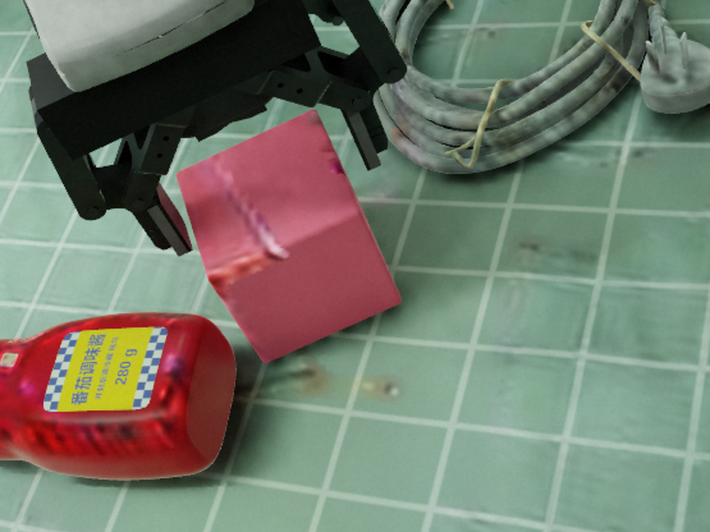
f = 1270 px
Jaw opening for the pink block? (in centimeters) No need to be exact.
about 7 cm
